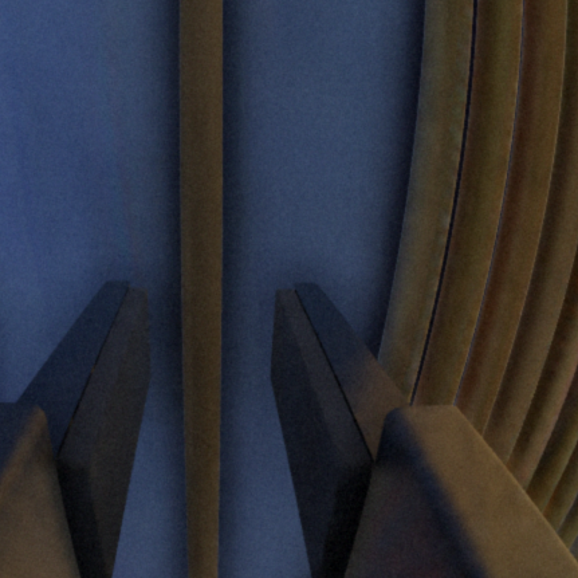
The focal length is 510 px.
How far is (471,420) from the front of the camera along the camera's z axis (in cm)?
11.6

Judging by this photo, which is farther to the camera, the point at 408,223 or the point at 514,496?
the point at 408,223

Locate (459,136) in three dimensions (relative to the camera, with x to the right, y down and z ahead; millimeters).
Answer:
(34, -30, 94)

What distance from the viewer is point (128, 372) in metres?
0.062

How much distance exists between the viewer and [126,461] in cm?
5.9

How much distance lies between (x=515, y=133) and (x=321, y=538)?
0.092m

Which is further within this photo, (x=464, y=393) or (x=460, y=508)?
(x=464, y=393)

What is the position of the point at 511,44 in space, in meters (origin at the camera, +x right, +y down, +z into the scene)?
(0.046, -0.049, 0.088)

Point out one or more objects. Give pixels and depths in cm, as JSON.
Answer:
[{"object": "tan stick", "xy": [427, 149], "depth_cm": 9.5}]

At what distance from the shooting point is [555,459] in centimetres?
12.6

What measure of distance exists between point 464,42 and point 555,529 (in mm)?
141

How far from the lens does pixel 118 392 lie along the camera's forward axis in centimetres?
5.5

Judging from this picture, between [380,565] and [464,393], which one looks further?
[464,393]

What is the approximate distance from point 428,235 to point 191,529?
0.091 meters

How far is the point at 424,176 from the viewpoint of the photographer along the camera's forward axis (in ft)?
0.316

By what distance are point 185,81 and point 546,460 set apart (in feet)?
0.435

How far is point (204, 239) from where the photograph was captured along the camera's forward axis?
0.094 m

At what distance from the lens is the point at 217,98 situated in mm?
88
